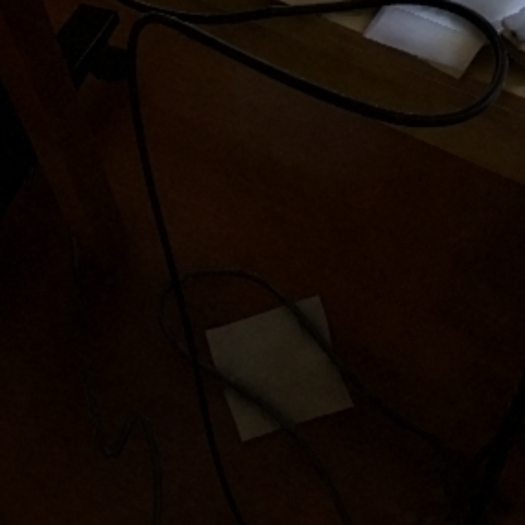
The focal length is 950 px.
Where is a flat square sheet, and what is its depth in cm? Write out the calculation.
Pixel: (266, 341)
Edge pixels: (261, 313), (296, 423)
Apparent size = √((296 − 261)² + (423 − 313)²) = 115 px
Actual size ≈ 15.9 cm
Distance from the camera = focal length × actual size / apparent size = 950 × 15.9 / 115 = 131.3 cm
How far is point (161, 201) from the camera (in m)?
1.460
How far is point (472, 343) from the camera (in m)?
1.264
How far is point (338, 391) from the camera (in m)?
1.245
